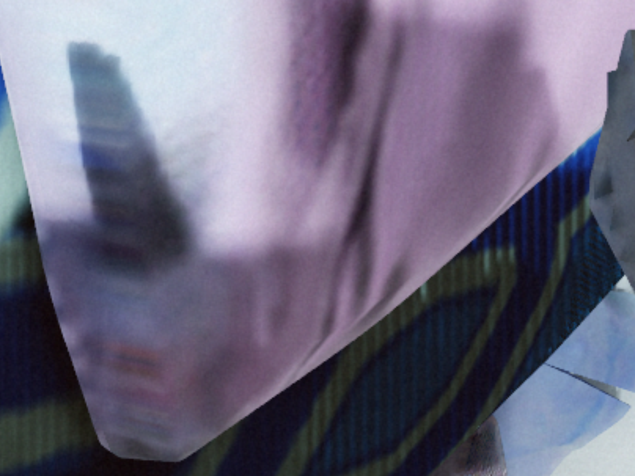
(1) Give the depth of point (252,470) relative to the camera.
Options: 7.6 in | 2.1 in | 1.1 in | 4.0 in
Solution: 7.6 in
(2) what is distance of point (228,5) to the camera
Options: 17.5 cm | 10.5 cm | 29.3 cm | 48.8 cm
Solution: 10.5 cm
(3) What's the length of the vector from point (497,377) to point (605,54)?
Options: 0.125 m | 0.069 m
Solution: 0.125 m
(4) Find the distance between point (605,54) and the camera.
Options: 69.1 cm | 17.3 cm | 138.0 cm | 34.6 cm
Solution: 17.3 cm
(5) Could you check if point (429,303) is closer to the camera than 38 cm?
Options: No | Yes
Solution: Yes
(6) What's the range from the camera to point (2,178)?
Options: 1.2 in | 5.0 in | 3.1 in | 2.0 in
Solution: 5.0 in
